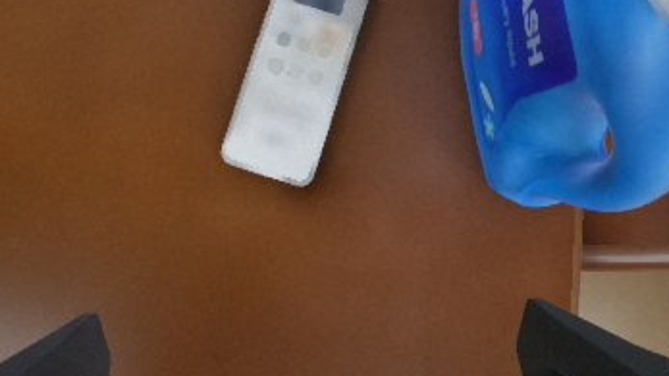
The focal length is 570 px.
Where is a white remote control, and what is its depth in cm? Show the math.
Position in the image: (270, 101)
Opposite edges: (253, 50), (344, 78)
Apparent span = sqrt((344 - 253)^2 + (78 - 50)^2) = 95 px
Real span ≈ 5.4 cm
Distance = focal length * real span / apparent span = 570 * 5.4 / 95 = 32.4 cm
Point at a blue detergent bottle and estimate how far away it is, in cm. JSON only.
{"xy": [585, 45], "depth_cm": 18.5}
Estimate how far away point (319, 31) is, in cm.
31.5
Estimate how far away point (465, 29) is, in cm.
31.3
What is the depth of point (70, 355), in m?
0.094
